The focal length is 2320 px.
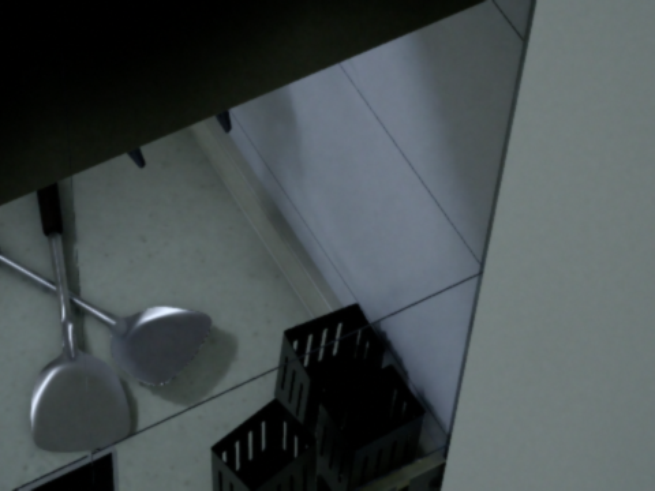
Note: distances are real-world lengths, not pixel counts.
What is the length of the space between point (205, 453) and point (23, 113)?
0.888 metres

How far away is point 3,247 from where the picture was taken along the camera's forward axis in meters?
2.400

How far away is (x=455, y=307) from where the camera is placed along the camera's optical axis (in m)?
2.043

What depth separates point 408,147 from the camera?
1.989 meters

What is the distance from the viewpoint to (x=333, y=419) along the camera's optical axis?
2.160 metres

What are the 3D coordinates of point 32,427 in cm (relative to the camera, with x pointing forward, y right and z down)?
(227.3, -28.9, 17.8)

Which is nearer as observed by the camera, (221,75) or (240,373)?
(221,75)

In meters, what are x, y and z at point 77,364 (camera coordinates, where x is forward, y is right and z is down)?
(2.292, -0.247, 0.118)

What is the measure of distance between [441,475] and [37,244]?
0.490 m

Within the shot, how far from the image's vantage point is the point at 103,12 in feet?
4.604

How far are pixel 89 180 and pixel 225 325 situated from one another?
0.750 feet

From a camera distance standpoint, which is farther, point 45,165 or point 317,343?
point 317,343

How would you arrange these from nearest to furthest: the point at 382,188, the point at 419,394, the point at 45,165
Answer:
the point at 45,165
the point at 382,188
the point at 419,394

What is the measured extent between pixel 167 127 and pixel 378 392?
744 mm

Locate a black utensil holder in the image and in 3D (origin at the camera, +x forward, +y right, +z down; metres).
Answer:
(378, 449), at (2.176, 0.048, 0.191)

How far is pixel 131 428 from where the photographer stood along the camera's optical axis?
229.0 centimetres

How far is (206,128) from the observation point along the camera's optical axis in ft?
8.017

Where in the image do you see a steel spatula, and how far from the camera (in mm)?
[52,433], 2273 mm

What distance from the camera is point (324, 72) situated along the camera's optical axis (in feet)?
6.893
